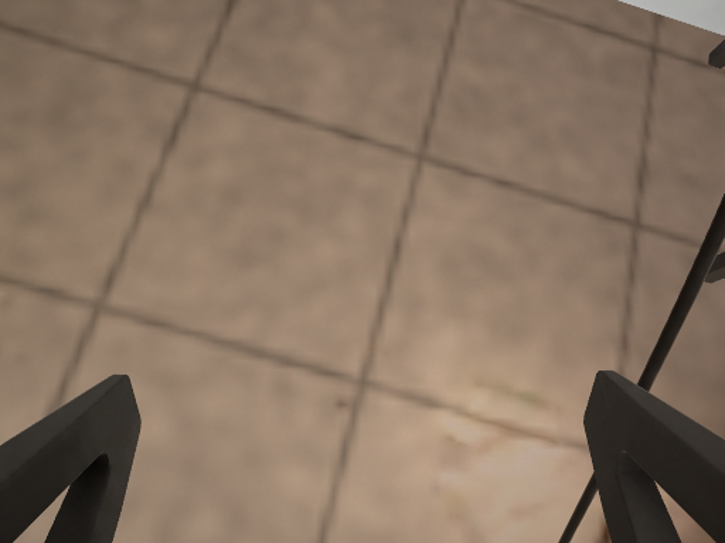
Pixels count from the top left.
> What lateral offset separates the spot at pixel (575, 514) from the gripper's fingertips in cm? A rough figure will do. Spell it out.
Right sixteen centimetres
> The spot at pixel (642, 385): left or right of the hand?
Right
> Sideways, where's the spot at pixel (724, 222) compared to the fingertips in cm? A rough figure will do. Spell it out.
Right sixteen centimetres
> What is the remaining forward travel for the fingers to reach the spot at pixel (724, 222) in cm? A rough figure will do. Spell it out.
Fifteen centimetres
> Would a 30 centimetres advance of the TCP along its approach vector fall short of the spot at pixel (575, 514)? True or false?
False
